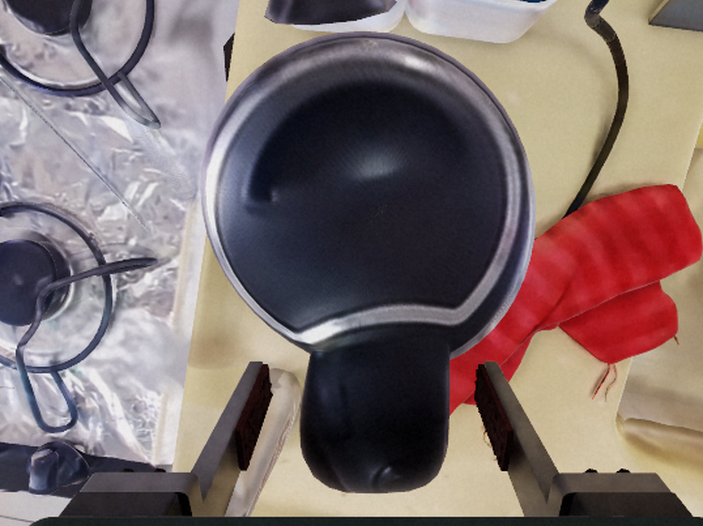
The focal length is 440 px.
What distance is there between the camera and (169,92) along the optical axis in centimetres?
37.3

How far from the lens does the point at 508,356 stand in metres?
0.31

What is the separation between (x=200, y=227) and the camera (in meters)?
0.38

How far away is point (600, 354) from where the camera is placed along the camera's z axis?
1.054 feet

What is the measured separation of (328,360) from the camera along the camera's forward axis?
4.94 inches

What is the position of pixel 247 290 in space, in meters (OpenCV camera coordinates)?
(-0.028, 0.008, 0.122)

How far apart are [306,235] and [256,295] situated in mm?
23

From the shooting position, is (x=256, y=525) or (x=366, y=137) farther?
(x=366, y=137)

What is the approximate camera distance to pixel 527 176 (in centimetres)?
12.9

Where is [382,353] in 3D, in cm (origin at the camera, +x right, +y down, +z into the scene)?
(0.9, 2.6, 12.4)

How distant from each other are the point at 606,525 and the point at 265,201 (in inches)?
4.17

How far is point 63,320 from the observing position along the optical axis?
395mm

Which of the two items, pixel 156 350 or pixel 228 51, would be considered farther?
pixel 228 51

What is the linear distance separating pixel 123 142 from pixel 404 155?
13.38 inches

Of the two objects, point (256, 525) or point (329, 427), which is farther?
point (329, 427)

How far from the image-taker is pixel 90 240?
14.93 inches

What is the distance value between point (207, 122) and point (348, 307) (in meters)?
0.31

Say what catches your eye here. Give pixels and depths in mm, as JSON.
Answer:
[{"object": "steel kettle", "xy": [352, 187], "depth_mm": 113}, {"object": "black kettle cord", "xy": [591, 17], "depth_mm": 203}]
